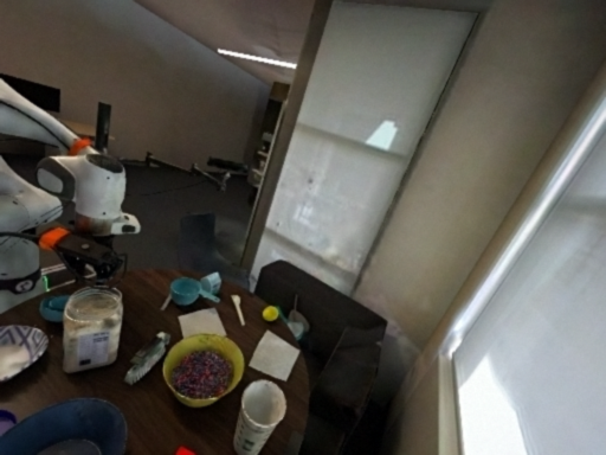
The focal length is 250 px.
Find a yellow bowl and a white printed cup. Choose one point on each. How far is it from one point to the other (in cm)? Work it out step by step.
Yellow bowl: at (231, 348), depth ≈ 64.5 cm
White printed cup: at (271, 398), depth ≈ 52.1 cm
Difference in the image plane ≈ 12.8 cm
Depth difference = 64.5 − 52.1 = 12.4 cm
Total distance = √(difference in the image plane² + depth difference²) = √(12.8² + 12.4²) = 17.8 cm
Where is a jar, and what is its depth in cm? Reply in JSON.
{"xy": [90, 357], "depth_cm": 52.3}
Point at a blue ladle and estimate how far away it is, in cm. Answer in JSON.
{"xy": [58, 316], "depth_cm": 58.5}
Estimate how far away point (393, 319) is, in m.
1.835
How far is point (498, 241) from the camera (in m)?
1.341
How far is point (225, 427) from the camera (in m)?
0.525
